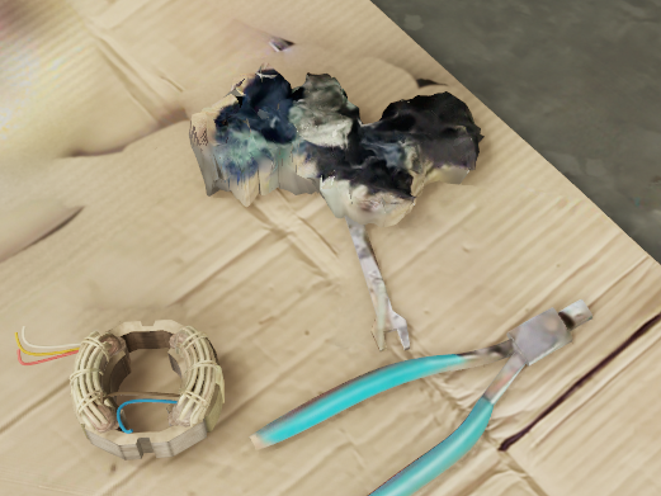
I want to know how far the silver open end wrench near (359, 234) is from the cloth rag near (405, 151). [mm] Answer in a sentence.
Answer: Going straight from the silver open end wrench near (359, 234) to the cloth rag near (405, 151) covers 68mm.
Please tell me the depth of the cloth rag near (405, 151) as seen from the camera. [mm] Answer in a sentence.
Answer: The cloth rag near (405, 151) has a depth from the camera of 1093mm.
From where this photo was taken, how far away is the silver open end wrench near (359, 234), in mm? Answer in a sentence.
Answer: The silver open end wrench near (359, 234) is at a depth of 1107mm.
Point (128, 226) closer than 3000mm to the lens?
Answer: Yes
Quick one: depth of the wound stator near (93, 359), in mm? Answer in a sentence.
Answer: The distance between the lens and the wound stator near (93, 359) is 1005mm.
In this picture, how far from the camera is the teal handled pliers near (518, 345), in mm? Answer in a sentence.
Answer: Seen from the camera, the teal handled pliers near (518, 345) lie at a depth of 1052mm.
